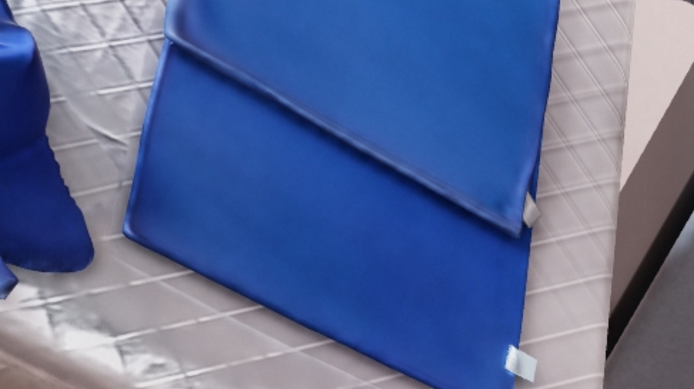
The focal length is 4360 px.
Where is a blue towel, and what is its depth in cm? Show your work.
Pixel: (220, 188)
Edges: (141, 135), (521, 330)
Size in pixels = sqrt((521 - 141)**2 + (330 - 135)**2) = 427 px
True size ~ 29.3 cm
Distance = focal length * true size / size in pixels = 4360 * 29.3 / 427 = 299.2 cm
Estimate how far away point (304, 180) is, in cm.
288.2
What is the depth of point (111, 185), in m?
2.781
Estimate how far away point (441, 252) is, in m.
2.912
